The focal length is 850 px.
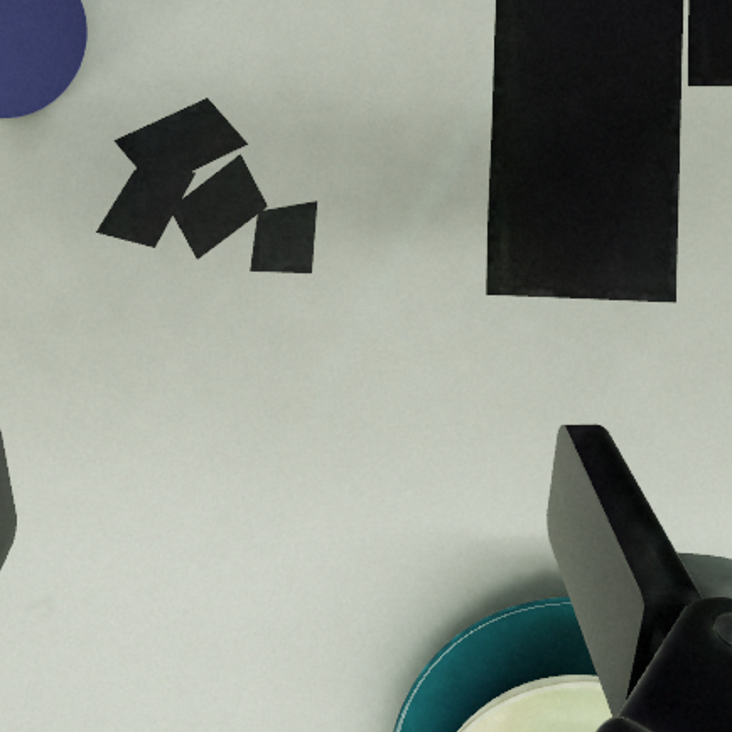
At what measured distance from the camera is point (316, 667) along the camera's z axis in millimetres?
248

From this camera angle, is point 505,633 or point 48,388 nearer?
point 505,633

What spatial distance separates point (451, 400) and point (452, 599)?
0.06 metres

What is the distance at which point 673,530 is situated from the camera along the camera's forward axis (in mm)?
237

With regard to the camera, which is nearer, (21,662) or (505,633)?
(505,633)

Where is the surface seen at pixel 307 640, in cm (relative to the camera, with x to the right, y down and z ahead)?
(-1.7, 7.7, 24.8)

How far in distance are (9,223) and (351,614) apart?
0.15 meters

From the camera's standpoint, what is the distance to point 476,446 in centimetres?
24.0

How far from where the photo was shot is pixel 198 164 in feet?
0.80

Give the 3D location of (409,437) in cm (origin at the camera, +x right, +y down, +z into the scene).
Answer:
(1.2, 2.0, 24.2)

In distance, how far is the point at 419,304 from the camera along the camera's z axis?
0.24 meters

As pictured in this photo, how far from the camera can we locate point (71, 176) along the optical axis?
0.25 meters

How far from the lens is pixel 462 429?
0.789ft

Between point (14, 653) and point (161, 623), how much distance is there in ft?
0.15

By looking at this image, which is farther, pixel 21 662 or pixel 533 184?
pixel 21 662

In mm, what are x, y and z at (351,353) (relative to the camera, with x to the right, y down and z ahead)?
(-4, -4, 242)

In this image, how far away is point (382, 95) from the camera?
0.24 meters

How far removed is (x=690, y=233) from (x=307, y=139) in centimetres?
10.8

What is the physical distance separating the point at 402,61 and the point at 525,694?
165 millimetres

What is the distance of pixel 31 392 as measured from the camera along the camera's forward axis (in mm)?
252

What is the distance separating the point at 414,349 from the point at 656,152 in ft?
0.28
